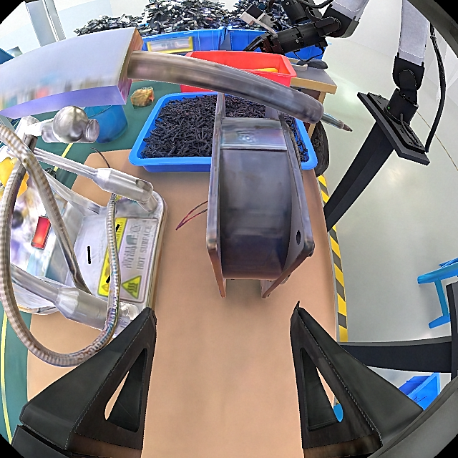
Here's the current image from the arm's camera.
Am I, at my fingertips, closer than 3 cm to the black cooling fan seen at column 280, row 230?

No

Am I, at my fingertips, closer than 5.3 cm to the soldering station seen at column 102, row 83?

No

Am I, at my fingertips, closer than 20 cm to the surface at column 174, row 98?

No

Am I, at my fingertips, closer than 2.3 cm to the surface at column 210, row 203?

No

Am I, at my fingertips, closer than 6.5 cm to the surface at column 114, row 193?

No

